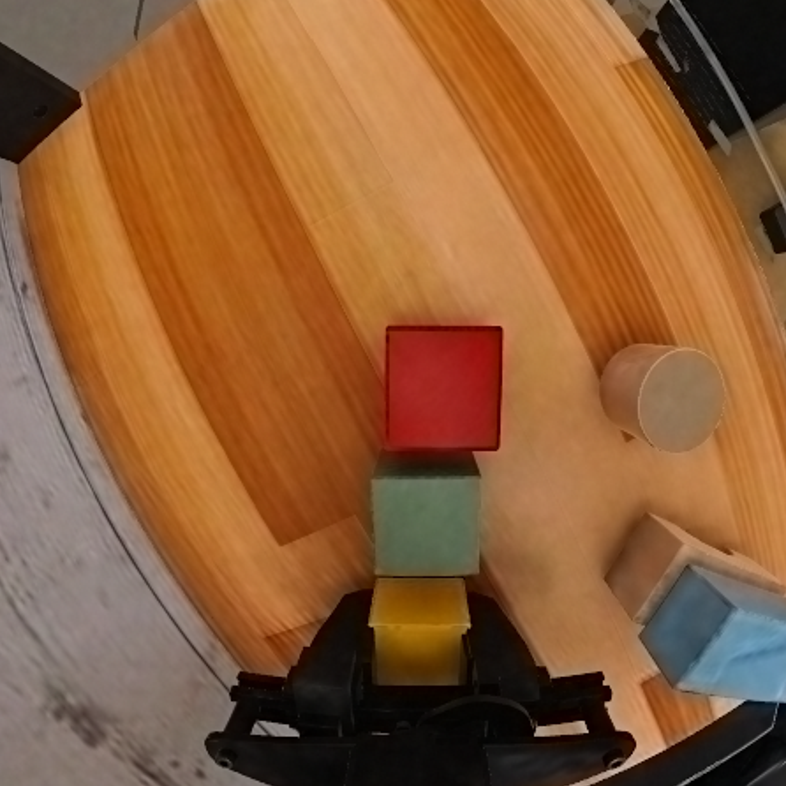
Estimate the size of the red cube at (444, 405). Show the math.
True size ≈ 3.1 cm
Edges: (444, 326), (444, 451)
Size in the image = 451 - 326 = 125 px
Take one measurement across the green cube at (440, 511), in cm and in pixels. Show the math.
True size ≈ 2.8 cm
Edges: (372, 511), (481, 511)
Size in the image = 481 - 372 = 109 px
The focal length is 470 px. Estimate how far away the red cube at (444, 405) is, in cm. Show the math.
Depth = focal length × true size / size in the image = 470 × 3.1 / 125 = 11.7 cm
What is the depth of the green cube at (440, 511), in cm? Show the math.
Depth = focal length × true size / size in the image = 470 × 2.8 / 109 = 12.1 cm
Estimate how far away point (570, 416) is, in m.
0.14
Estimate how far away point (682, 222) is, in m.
0.14
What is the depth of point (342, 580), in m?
0.15
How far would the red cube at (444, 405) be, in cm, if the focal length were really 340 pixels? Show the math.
Depth = focal length × true size / size in the image = 340 × 3.1 / 125 = 8.4 cm
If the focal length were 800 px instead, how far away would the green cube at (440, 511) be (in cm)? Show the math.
Depth = focal length × true size / size in the image = 800 × 2.8 / 109 = 20.6 cm
